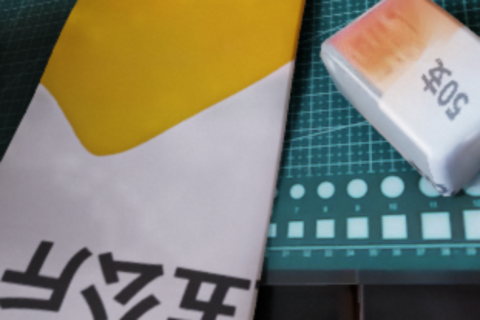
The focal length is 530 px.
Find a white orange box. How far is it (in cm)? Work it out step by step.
Location: (442, 73)
Endpoints: (378, 130), (474, 34)
Span in the image = sqrt((474 - 378)^2 + (130 - 34)^2) = 136 px
Physical span ≈ 5.7 cm
Depth = focal length * physical span / span in the image = 530 * 5.7 / 136 = 22.2 cm
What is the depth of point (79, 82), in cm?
28.2
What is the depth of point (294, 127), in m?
0.26
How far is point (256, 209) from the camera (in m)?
0.24
